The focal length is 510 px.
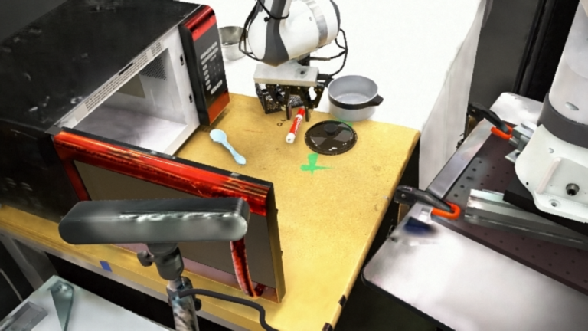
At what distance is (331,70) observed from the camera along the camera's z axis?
1425mm

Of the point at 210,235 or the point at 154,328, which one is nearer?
the point at 210,235

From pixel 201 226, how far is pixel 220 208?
23 mm

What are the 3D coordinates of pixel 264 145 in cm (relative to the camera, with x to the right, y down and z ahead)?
(-6.9, -4.8, 120.3)

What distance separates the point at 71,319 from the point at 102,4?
0.72m

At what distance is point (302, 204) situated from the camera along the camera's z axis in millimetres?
1056

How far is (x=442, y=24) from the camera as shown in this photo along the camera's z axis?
158.5 cm

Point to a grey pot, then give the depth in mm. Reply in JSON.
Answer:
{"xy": [346, 95], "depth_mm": 1323}

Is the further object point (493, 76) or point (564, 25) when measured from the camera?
point (493, 76)

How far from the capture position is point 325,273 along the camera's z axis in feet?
3.04

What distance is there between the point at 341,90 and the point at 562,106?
67.1 cm

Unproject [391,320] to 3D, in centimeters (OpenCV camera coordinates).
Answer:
(31.5, 50.0, 165.1)

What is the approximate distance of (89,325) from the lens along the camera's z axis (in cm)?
116.1

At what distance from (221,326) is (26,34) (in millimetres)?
1051

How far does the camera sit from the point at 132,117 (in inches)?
48.18

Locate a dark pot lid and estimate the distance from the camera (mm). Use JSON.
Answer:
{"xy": [325, 144], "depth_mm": 1165}

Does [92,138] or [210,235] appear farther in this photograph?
[92,138]

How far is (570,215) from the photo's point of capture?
0.74 m

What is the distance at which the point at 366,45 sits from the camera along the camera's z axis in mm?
1514
